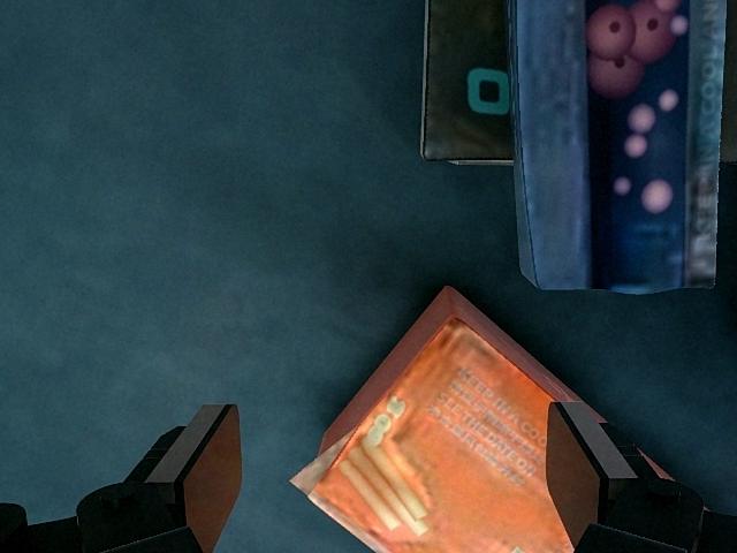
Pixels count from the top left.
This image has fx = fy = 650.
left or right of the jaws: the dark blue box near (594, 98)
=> right
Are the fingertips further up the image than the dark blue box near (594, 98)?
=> no
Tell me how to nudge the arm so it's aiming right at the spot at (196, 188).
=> left: 0.080 meters / up: 0.049 meters
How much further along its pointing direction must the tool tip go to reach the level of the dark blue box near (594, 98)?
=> 0.020 meters
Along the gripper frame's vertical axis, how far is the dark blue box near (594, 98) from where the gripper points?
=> up: 0.077 meters
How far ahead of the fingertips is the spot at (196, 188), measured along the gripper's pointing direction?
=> 0.124 meters
